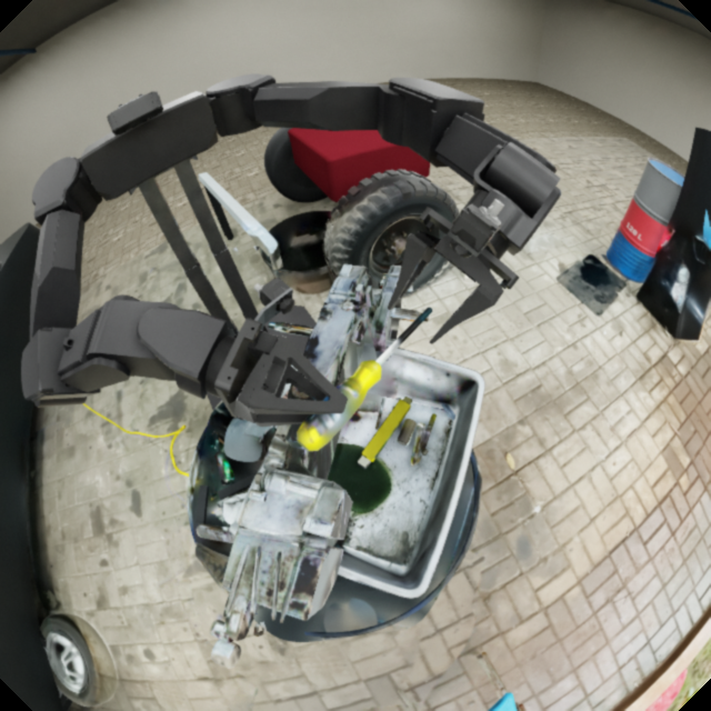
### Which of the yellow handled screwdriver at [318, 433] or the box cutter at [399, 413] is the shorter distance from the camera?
The yellow handled screwdriver

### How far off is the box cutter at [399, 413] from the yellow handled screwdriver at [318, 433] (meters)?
Around 0.366 meters

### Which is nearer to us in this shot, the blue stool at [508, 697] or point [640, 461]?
The blue stool at [508, 697]

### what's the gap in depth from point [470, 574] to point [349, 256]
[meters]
Around 0.348 meters

